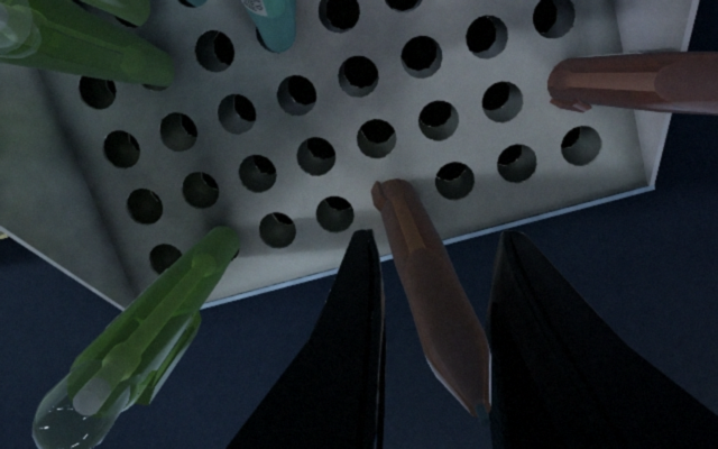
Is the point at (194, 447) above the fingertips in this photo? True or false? False
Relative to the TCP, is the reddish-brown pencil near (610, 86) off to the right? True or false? True
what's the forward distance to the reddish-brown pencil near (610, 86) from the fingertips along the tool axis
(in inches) 1.5
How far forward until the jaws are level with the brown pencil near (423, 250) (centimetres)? 0.8
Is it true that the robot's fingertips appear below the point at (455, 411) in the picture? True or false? False
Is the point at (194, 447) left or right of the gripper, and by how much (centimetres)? 7.8 to the left
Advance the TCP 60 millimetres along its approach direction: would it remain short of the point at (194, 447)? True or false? False
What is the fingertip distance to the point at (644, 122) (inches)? 3.4
